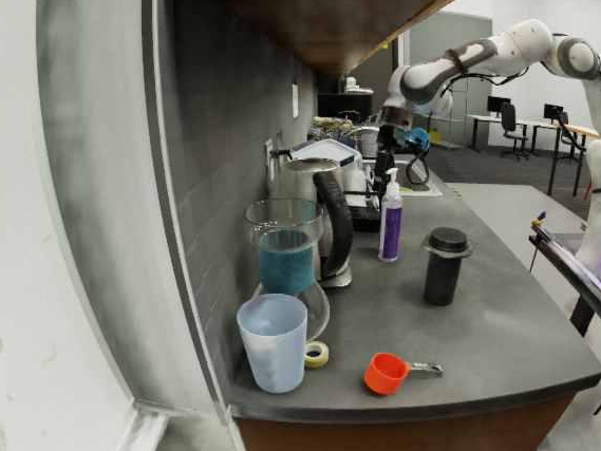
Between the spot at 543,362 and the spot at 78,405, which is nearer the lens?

spot at 78,405

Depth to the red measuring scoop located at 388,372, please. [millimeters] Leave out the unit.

447

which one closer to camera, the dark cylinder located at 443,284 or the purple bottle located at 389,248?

dark cylinder

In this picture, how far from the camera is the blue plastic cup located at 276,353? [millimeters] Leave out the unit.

385

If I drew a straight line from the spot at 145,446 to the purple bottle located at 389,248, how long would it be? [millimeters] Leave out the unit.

611

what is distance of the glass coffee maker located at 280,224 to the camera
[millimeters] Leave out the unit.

533

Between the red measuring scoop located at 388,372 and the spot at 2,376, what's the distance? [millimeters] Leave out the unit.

473

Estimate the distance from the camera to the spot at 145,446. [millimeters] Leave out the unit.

366

